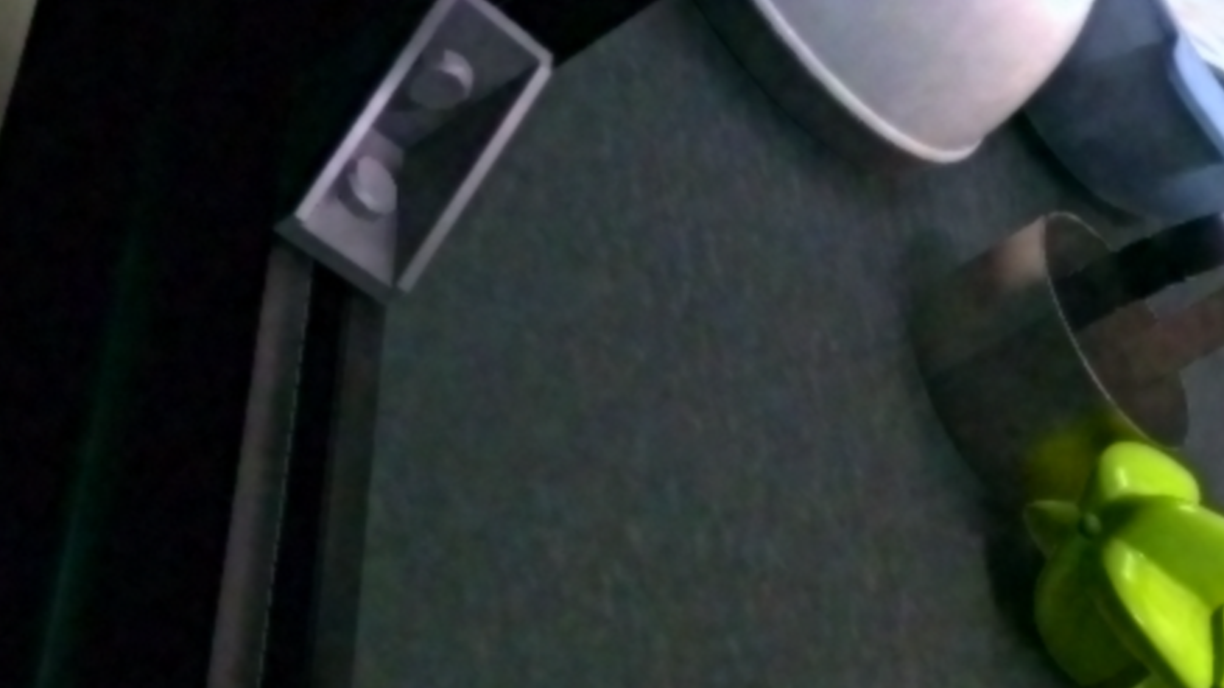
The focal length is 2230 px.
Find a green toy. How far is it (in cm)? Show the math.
Location: (1161, 597)
Edges: (1053, 500), (1212, 654)
Span in pixels = sqrt((1212 - 1053)^2 + (654 - 500)^2) = 221 px
Physical span ≈ 4.2 cm
Depth = focal length * physical span / span in pixels = 2230 * 4.2 / 221 = 42.4 cm
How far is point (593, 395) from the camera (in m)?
0.35
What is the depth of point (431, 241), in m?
0.28
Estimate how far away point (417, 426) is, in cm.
31.0
